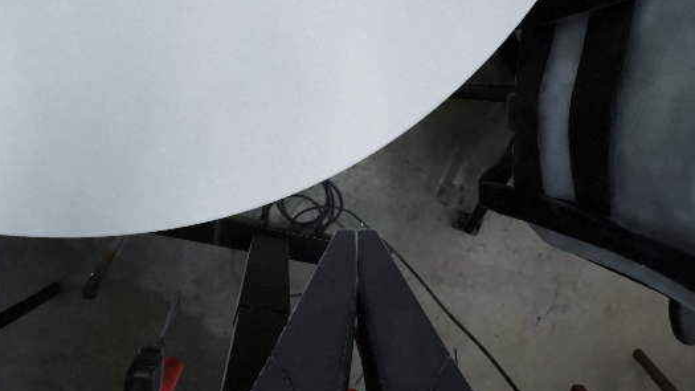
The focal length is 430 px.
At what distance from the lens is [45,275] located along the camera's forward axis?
3.468 ft

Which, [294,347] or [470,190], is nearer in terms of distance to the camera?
[294,347]

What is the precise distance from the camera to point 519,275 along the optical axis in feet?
4.02

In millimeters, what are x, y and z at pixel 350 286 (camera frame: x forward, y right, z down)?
(76, 0, 16)

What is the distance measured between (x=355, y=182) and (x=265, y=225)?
251 mm

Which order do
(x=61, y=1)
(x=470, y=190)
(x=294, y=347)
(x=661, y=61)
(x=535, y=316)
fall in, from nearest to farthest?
(x=294, y=347) < (x=61, y=1) < (x=661, y=61) < (x=470, y=190) < (x=535, y=316)

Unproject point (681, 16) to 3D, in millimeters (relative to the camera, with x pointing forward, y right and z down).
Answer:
(469, 357, -191)

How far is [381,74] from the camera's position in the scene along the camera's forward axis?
0.35 metres

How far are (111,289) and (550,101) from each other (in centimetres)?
106.5

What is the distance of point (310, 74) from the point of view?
0.34m

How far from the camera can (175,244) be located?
42.55 inches

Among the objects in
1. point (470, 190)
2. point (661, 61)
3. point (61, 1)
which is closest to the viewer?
point (61, 1)

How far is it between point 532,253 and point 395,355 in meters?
1.27

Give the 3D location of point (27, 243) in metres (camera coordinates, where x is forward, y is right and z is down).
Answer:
(1.034, -0.768, 0.115)

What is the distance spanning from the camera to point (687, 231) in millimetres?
485

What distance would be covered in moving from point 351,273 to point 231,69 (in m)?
0.29

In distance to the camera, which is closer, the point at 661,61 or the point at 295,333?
the point at 295,333

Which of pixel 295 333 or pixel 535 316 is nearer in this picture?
pixel 295 333

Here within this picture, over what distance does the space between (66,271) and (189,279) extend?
29.2 cm

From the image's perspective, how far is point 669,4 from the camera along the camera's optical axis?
0.49m

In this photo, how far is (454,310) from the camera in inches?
48.24

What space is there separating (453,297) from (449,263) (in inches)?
4.16

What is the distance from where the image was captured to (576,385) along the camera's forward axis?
4.387ft
